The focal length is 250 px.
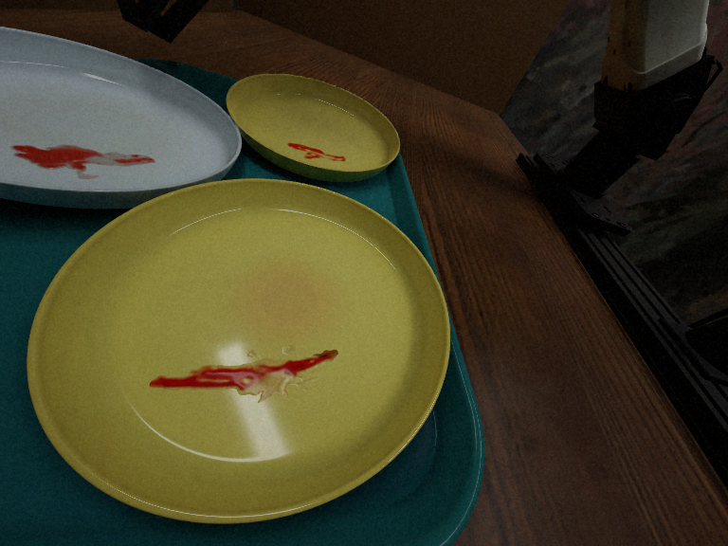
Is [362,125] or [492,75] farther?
[492,75]

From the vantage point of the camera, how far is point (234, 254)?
153 mm

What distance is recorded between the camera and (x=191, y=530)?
8.0 centimetres

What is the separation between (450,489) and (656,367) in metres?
0.229

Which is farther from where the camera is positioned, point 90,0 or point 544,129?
point 544,129

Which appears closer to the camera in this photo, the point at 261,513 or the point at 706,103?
the point at 261,513

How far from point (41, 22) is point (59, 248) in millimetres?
407

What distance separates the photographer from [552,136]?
0.820m

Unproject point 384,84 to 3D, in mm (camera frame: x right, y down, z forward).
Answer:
(49, -455, 594)

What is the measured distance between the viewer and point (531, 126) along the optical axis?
2.654 feet

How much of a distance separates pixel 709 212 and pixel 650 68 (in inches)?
48.36

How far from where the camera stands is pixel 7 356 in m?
0.097

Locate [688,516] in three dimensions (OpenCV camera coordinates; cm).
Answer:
(18.0, 13.5, 13.6)

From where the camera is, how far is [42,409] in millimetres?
75

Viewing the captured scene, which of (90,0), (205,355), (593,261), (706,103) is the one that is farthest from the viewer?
(706,103)

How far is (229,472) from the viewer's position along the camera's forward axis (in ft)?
0.298

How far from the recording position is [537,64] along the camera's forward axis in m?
0.701

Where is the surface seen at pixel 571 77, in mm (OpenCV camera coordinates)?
(599, -566, 710)

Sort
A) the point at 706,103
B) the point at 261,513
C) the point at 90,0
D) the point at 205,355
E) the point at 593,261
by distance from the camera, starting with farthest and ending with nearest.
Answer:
the point at 706,103
the point at 90,0
the point at 593,261
the point at 205,355
the point at 261,513

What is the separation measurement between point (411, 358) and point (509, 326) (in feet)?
0.327

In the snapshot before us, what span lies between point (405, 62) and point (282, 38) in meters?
0.340

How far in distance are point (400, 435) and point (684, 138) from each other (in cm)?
130.3

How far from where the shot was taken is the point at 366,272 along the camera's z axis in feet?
0.573
